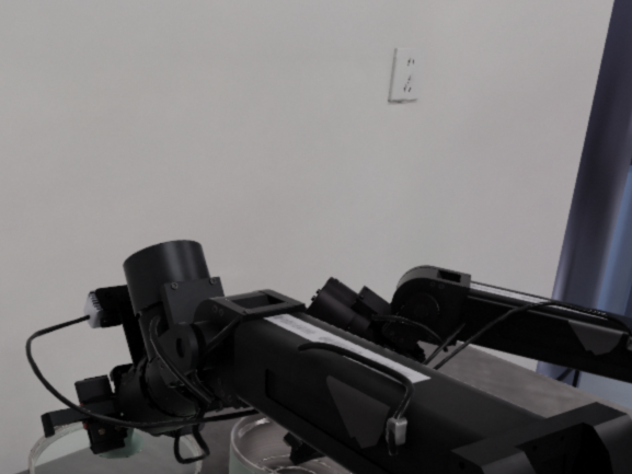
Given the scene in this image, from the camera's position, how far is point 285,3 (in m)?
1.133

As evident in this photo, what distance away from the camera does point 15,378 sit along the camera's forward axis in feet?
3.126

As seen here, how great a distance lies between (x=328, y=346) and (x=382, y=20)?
100.5 cm

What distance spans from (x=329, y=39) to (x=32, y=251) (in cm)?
56.9

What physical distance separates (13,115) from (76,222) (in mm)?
160

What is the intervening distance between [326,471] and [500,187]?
0.969m

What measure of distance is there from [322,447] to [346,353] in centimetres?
4.9

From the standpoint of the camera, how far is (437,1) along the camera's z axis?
140.2 cm

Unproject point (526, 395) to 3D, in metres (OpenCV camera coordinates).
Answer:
(0.359, 0.274, 1.370)

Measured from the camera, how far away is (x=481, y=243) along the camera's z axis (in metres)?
1.756

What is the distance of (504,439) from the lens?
301 millimetres

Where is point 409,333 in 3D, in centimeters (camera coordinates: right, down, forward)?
(8.6, 9.0, 73.7)

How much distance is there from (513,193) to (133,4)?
3.602ft

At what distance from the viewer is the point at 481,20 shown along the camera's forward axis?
152.0 centimetres

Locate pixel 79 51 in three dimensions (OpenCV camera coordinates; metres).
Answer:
(-0.279, -0.218, 0.906)

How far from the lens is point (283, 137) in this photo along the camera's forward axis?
1.202 metres

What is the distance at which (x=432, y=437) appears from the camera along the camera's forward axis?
323 mm

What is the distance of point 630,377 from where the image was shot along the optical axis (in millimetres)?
711
